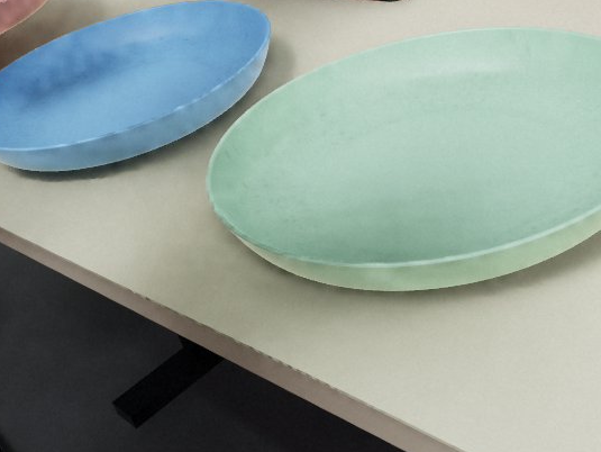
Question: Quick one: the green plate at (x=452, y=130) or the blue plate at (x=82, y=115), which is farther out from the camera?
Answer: the blue plate

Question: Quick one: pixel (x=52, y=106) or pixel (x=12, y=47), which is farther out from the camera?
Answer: pixel (x=12, y=47)

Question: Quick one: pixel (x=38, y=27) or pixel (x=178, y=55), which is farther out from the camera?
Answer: pixel (x=38, y=27)

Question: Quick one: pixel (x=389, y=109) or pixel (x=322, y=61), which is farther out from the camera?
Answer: pixel (x=322, y=61)

